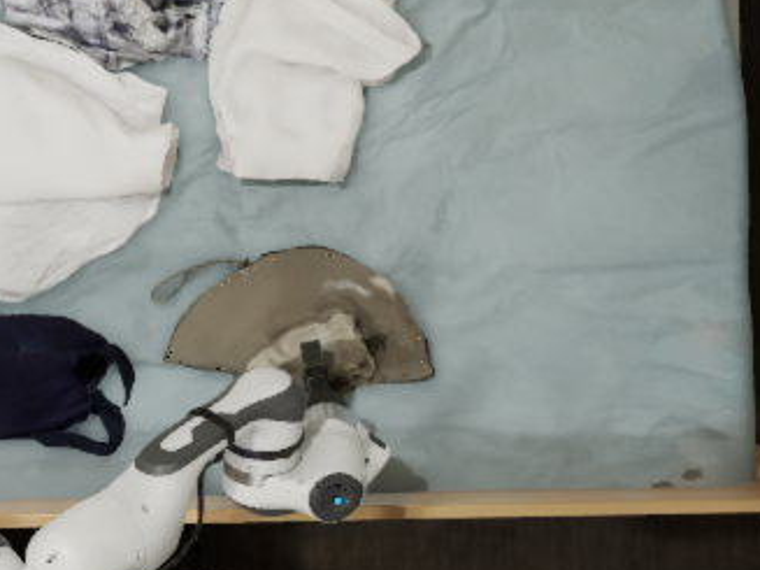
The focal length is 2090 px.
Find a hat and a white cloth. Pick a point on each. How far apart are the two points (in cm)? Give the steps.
Hat: pixel (284, 294), depth ≈ 294.0 cm
White cloth: pixel (8, 189), depth ≈ 288.4 cm
Offset across the image ≈ 40.6 cm
Depth offset = 294.0 - 288.4 = 5.6 cm
Total distance = sqrt(offset across the image^2 + depth offset^2) = sqrt(40.6^2 + 5.6^2) = 41.0 cm
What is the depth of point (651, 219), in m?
2.991
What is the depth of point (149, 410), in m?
2.939
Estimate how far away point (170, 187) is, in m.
2.966
